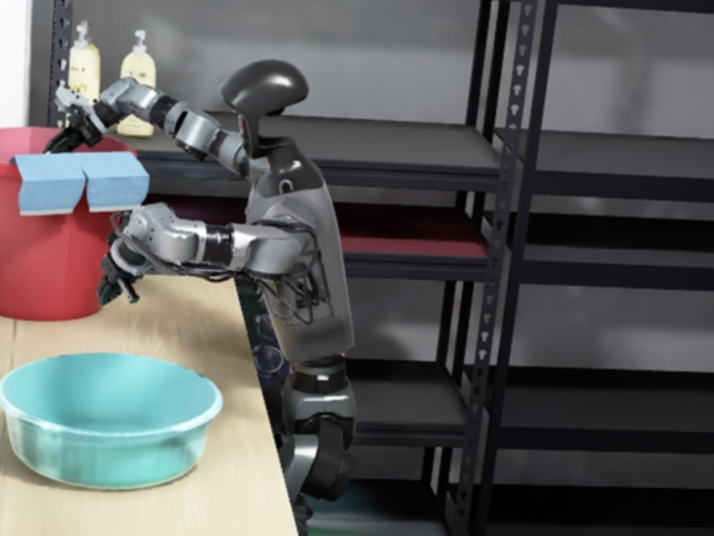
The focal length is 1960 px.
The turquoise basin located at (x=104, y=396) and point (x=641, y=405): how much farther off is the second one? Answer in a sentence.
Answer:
Subtracting the depth of the turquoise basin located at (x=104, y=396) from that of point (x=641, y=405) gives 1.18 m.
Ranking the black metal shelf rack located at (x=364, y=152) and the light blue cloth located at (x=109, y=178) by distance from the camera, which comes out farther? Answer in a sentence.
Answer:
Looking at the black metal shelf rack located at (x=364, y=152) and the light blue cloth located at (x=109, y=178), the one further back is the black metal shelf rack.
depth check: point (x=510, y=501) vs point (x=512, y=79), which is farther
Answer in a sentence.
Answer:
Of the pair point (x=510, y=501) and point (x=512, y=79), the one farther out is point (x=510, y=501).
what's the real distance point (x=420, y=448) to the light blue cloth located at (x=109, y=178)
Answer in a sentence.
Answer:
Taking depth into account, point (x=420, y=448) and the light blue cloth located at (x=109, y=178) are 1.37 m apart.
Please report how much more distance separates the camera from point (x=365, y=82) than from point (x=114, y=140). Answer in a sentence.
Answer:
Taking point (x=114, y=140) as the reference, point (x=365, y=82) is farther away by 0.63 m.
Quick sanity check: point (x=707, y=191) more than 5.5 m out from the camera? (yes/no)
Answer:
No
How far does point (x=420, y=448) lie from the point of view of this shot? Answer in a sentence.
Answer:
Point (x=420, y=448) lies at roughly 4.46 m from the camera.
